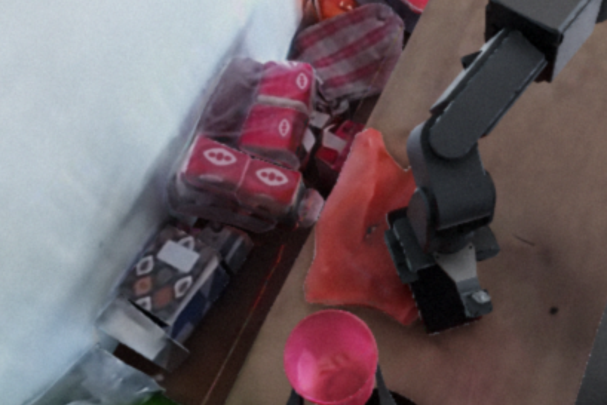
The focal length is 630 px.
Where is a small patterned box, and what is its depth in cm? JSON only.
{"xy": [158, 294], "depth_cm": 110.3}
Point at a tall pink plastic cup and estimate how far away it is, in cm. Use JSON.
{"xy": [322, 376], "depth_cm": 70.8}
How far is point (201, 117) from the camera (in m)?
1.12
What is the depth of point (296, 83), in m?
1.23
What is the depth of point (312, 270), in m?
0.86
